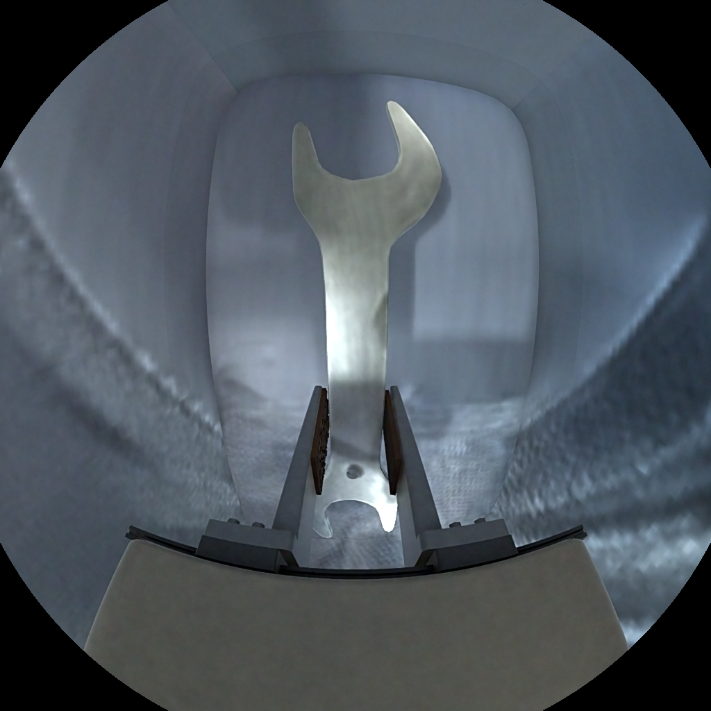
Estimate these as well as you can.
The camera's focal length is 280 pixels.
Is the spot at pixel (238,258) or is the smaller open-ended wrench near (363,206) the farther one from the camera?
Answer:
spot at pixel (238,258)
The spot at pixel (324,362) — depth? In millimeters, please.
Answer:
189
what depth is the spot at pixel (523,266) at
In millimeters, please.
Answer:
171
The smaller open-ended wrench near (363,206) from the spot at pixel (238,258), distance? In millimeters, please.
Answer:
103
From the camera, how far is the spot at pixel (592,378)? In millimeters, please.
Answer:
125
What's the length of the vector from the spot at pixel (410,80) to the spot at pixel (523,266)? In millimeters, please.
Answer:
170
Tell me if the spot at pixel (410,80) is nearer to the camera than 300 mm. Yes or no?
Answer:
Yes.
